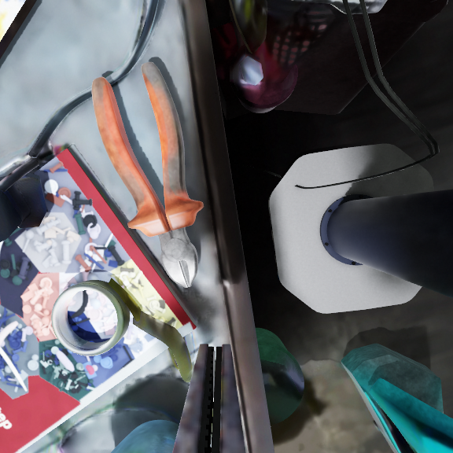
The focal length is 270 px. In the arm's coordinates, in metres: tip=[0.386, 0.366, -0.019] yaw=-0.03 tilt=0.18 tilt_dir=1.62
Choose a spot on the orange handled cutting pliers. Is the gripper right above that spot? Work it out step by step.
Orange handled cutting pliers: pixel (127, 167)
Spot straight below the gripper: (219, 318)
Error right in the picture ~ -0.061 m
Error up in the picture ~ 0.111 m
Picture right, in the arm's axes = (cos(yaw), sin(yaw)) = (cos(-0.03), sin(-0.03)) = (1.000, -0.030)
Picture up, in the arm's axes = (-sin(yaw), cos(yaw)) = (0.030, 1.000)
Move = error right * picture right + error up * picture up = -0.061 * (1.000, -0.030) + 0.111 * (0.030, 1.000) = (-0.058, 0.113) m
Target = tip + move = (0.386, 0.366) + (-0.058, 0.113) = (0.328, 0.479) m
Distance to move = sqrt((-0.058)**2 + 0.113**2) = 0.127 m
Lined up (within 0.02 m)? 0.127 >= 0.02, so no
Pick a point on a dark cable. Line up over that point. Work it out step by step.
Dark cable: pixel (134, 56)
Spot straight below the gripper: (219, 318)
Error right in the picture ~ -0.060 m
Error up in the picture ~ 0.190 m
Picture right, in the arm's axes = (cos(yaw), sin(yaw)) = (cos(-0.03), sin(-0.03)) = (1.000, -0.030)
Picture up, in the arm's axes = (-sin(yaw), cos(yaw)) = (0.030, 1.000)
Move = error right * picture right + error up * picture up = -0.060 * (1.000, -0.030) + 0.190 * (0.030, 1.000) = (-0.054, 0.192) m
Target = tip + move = (0.386, 0.366) + (-0.054, 0.192) = (0.332, 0.558) m
Distance to move = sqrt((-0.054)**2 + 0.192**2) = 0.199 m
Lined up before moving (within 0.02 m)? 0.199 >= 0.02, so no
